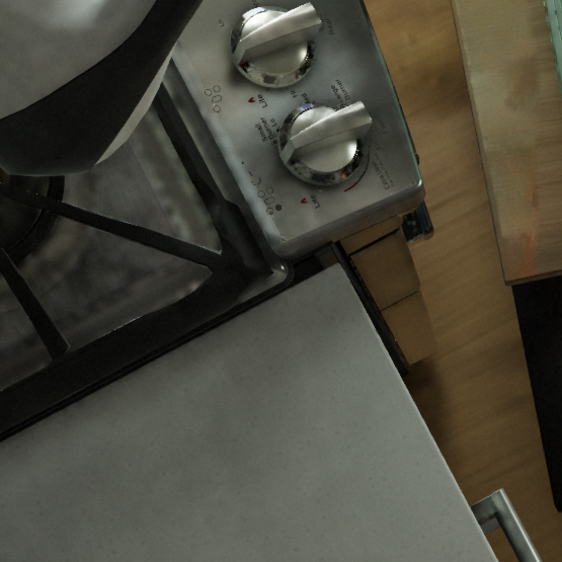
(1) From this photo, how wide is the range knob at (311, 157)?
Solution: Around 53 mm
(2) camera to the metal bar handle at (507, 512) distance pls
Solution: Around 1197 mm
